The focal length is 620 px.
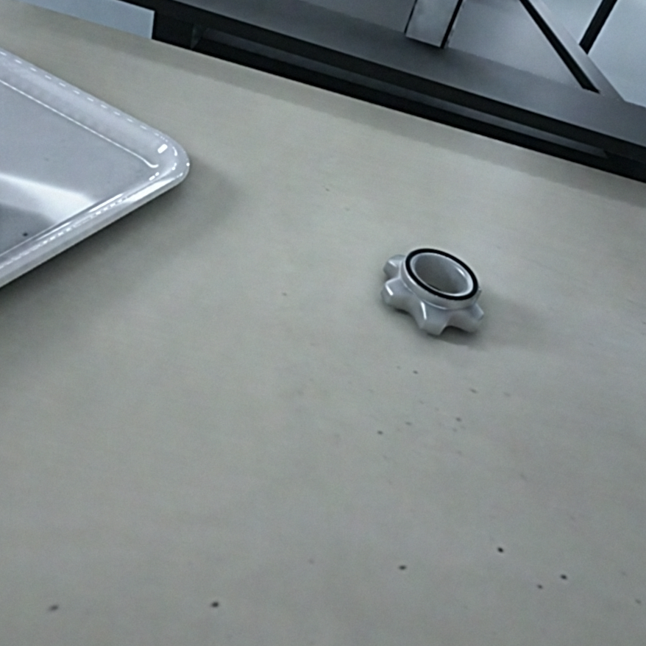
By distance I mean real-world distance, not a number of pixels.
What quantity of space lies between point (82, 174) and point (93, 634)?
0.670 ft

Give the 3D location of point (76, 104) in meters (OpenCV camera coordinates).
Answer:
(-0.134, -0.118, 0.326)

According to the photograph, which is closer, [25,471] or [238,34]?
[25,471]

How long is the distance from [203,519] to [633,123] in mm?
482

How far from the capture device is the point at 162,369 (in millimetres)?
228

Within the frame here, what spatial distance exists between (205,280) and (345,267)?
7.2 cm

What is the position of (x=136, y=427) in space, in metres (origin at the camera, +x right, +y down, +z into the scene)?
(-0.062, 0.034, 0.208)

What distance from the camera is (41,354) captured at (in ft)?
0.715

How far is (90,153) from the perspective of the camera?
0.305 meters

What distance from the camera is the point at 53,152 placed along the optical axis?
0.973 feet

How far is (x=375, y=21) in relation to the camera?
59.1 centimetres

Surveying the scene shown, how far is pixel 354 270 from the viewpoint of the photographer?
303 millimetres

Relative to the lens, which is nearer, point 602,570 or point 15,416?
point 15,416

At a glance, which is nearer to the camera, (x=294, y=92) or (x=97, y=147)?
(x=97, y=147)

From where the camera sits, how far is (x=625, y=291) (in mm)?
361

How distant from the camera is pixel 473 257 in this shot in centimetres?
34.3

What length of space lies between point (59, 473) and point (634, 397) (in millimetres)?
247
